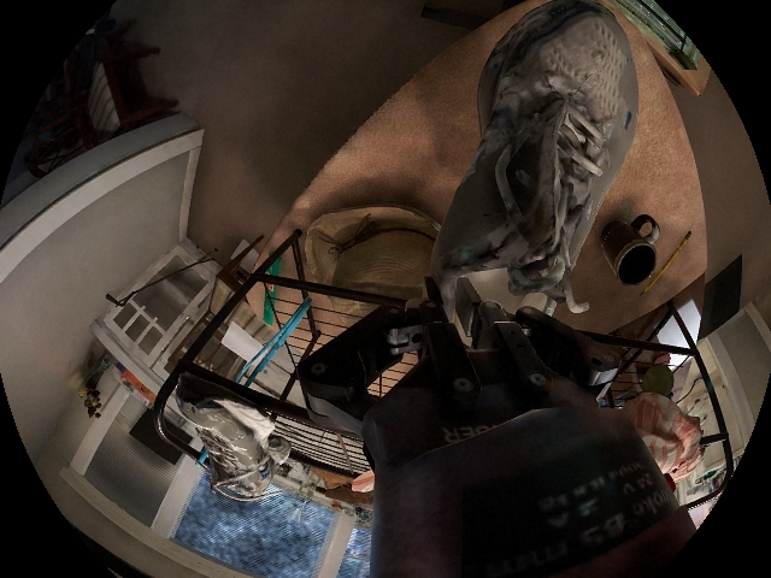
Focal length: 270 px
Compare the blue clothes hanger and the brown mug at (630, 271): which is nearer the fingertips?
blue clothes hanger
